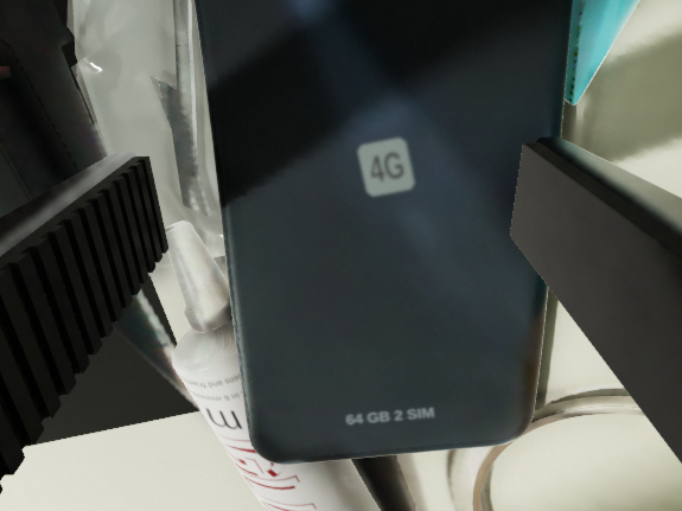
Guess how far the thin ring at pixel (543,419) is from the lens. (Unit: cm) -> About 13.5 centimeters.
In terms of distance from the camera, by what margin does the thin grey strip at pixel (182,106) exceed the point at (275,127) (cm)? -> About 4.0 centimeters.
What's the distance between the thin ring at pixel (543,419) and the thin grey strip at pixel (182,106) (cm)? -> About 13.6 centimeters.
